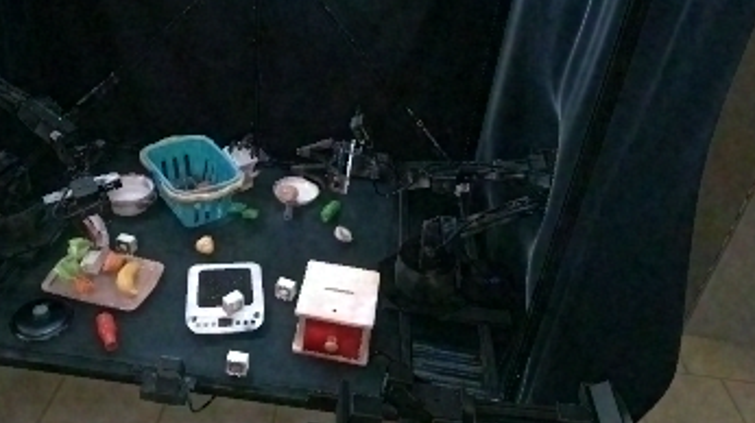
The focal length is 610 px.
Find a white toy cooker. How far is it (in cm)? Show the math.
Position in the image: (234, 275)
Edge pixels: (188, 299), (263, 299)
Size in the image = 263 - 188 = 75 px
Actual size ≈ 15.3 cm
Distance = focal length · actual size / size in the image = 610 · 15.3 / 75 = 124.4 cm
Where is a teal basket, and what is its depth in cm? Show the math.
Position in the image: (151, 160)
Edge pixels: (163, 198), (222, 152)
Size in the image = √((222 - 163)² + (198 - 152)²) = 75 px
Actual size ≈ 18.3 cm
Distance = focal length · actual size / size in the image = 610 · 18.3 / 75 = 148.8 cm
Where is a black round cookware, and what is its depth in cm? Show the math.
Position in the image: (51, 315)
Edge pixels: (10, 319), (71, 319)
Size in the image = 71 - 10 = 61 px
Actual size ≈ 11.3 cm
Distance = focal length · actual size / size in the image = 610 · 11.3 / 61 = 113.0 cm
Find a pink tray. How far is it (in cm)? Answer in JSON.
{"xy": [145, 288], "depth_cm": 129.5}
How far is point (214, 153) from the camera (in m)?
1.589
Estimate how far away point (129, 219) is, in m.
1.510
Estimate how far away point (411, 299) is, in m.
1.309
